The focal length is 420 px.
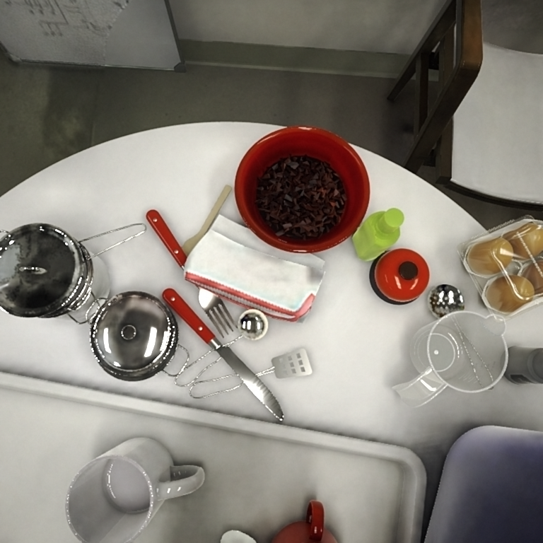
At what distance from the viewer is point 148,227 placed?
548 millimetres

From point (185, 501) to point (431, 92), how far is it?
1.435 meters

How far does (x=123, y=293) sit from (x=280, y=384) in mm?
215

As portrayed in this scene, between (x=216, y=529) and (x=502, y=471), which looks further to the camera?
(x=216, y=529)

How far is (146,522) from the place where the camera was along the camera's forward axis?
0.384 meters

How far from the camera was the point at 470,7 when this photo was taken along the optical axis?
769mm

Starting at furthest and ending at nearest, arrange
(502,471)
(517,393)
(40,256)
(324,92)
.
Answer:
(324,92) > (517,393) > (40,256) > (502,471)

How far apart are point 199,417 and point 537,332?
1.401 ft

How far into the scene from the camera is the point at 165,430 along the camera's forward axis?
0.491 meters

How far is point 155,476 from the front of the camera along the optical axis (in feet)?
1.351

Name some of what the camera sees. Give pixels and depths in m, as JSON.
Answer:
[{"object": "chair", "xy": [469, 138], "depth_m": 0.928}, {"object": "clear measuring jug", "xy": [440, 343], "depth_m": 0.519}, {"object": "white mug", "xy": [128, 506], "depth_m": 0.467}, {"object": "folded towel", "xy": [235, 260], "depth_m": 0.508}, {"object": "knife", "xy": [252, 378], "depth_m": 0.504}, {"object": "red bowl", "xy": [307, 205], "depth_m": 0.520}]

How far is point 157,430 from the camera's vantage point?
49.1 centimetres

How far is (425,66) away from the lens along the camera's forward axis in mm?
1045

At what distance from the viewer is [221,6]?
1.208 metres

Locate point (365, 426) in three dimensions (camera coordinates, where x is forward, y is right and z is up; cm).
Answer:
(50.0, 11.1, -18.5)

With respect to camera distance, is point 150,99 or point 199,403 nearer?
point 199,403

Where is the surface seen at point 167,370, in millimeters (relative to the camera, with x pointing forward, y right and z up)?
(510, -126, -121)

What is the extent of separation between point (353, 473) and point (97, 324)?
340 millimetres
